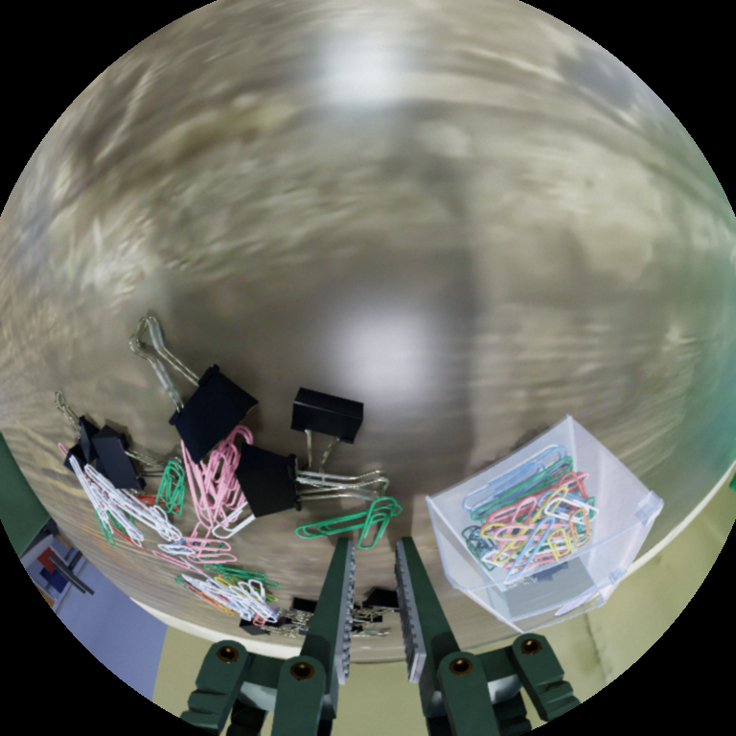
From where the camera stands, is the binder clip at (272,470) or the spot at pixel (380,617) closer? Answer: binder clip at (272,470)
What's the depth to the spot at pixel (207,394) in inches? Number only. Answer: 3
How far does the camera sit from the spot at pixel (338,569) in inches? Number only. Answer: 3
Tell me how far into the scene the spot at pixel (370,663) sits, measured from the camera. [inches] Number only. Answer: 10
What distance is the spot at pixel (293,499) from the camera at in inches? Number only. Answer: 4
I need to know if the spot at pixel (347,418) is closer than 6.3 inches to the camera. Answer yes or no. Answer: Yes.
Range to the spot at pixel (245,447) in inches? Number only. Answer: 3
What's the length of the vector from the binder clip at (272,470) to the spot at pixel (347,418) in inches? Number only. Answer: 1
